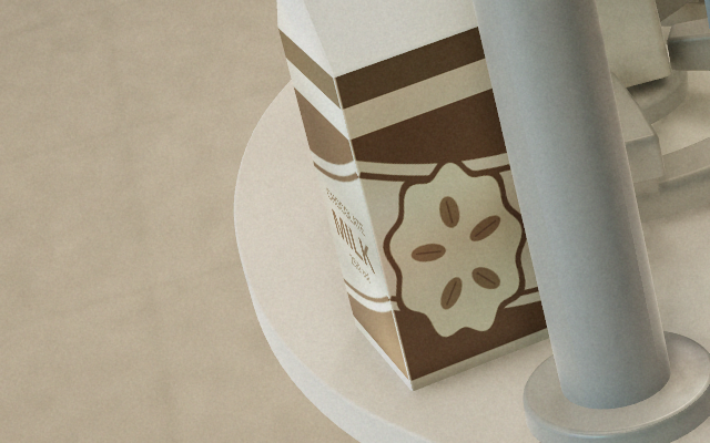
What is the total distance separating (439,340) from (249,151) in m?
0.150

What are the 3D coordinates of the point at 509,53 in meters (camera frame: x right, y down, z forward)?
(0.029, -0.032, 0.429)

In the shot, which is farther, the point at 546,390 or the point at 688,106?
the point at 688,106

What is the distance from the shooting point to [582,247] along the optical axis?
17.53 inches

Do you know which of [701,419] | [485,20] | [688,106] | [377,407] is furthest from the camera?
[688,106]

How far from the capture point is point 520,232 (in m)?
0.491

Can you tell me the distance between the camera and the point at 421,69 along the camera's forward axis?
0.469 metres

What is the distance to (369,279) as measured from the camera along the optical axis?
497mm

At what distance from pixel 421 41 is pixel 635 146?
82mm

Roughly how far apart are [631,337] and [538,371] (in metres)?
0.032

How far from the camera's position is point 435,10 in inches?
18.46

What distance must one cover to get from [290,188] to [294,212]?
0.014 metres

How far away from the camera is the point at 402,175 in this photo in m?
0.476

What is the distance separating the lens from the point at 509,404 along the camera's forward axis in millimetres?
483

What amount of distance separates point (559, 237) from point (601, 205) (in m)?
0.011

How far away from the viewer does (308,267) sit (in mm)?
559

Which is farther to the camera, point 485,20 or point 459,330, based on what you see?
point 459,330

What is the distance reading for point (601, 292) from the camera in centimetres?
45.0

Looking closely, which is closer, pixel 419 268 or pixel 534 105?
pixel 534 105

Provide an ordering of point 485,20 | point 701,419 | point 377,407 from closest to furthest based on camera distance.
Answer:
point 485,20 < point 701,419 < point 377,407

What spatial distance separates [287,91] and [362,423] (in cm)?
18.2

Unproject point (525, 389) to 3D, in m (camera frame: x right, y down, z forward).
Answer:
(0.036, 0.035, 0.477)

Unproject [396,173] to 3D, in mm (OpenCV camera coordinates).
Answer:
(9, -10, 476)
